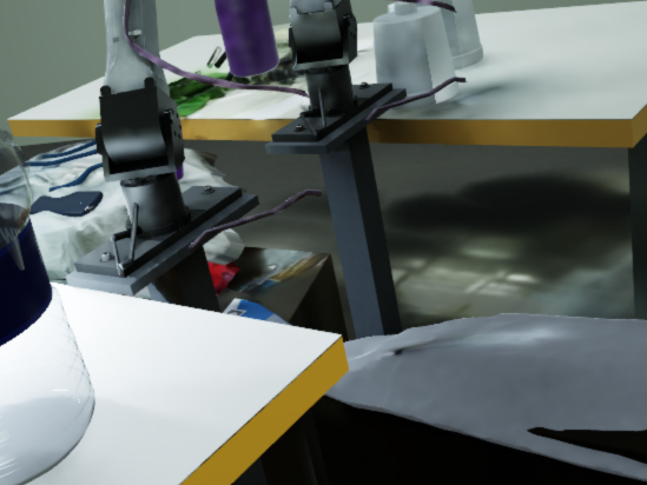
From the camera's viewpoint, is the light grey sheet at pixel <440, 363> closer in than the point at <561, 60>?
yes

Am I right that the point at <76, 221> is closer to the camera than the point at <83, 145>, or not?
yes

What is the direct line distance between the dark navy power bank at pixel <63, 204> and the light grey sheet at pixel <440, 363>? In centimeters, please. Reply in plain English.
approx 75 cm

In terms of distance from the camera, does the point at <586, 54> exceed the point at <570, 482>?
yes

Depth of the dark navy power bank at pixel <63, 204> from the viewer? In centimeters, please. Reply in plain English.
Approximately 158 cm.

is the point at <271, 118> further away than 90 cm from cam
yes

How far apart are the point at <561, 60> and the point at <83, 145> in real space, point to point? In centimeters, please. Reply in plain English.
About 87 cm apart.

